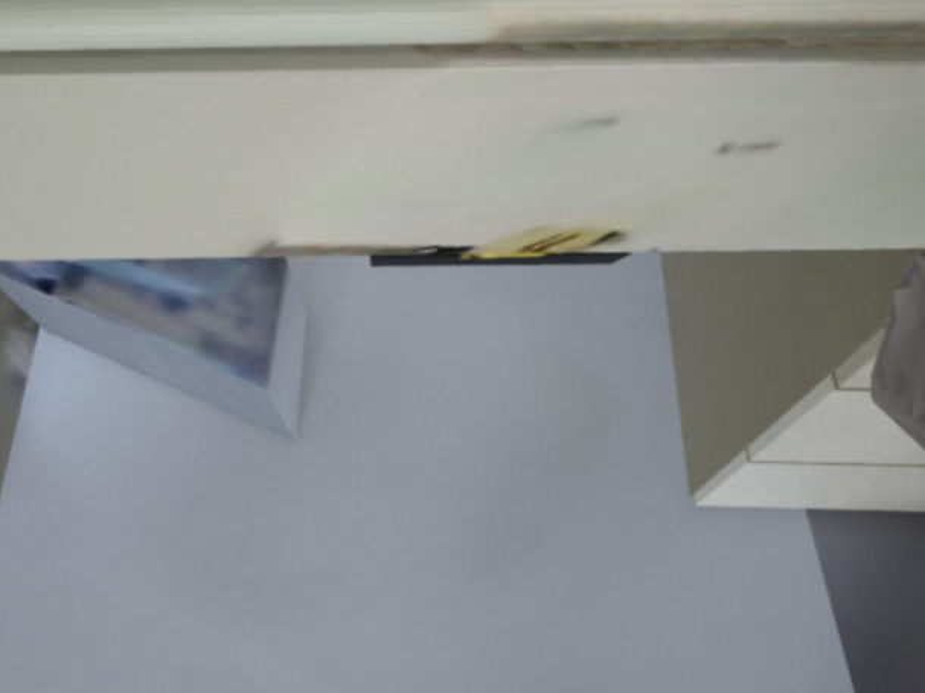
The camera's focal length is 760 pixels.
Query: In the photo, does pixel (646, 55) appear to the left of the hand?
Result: no
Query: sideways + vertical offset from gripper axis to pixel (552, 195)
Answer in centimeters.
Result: right by 5.4 centimeters and down by 6.4 centimeters
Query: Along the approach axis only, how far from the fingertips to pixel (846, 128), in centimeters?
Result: 24.7 centimeters
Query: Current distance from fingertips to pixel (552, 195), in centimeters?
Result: 28.6 centimeters
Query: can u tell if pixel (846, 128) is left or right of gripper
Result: right
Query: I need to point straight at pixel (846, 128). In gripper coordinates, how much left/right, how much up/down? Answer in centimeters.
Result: right by 16.5 centimeters and down by 2.9 centimeters
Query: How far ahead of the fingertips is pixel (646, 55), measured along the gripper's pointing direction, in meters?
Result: 0.230 meters
